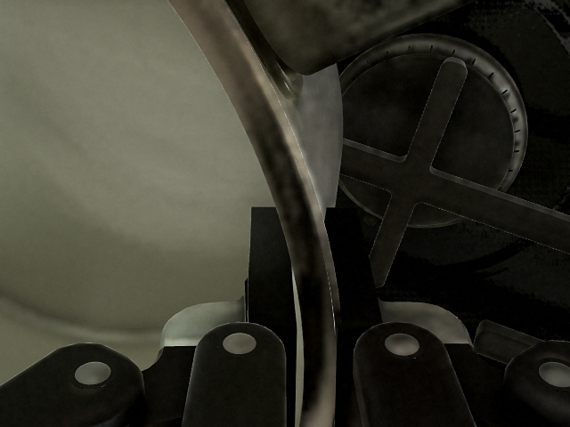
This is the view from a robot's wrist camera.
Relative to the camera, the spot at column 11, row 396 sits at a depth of 9 centimetres.
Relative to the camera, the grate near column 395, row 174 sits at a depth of 27 centimetres.
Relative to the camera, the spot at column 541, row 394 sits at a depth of 9 centimetres.
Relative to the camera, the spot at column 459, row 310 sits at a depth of 36 centimetres.
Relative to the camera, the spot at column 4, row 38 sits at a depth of 21 centimetres.
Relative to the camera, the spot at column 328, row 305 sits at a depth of 11 centimetres.
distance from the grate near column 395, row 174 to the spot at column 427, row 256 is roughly 9 centimetres
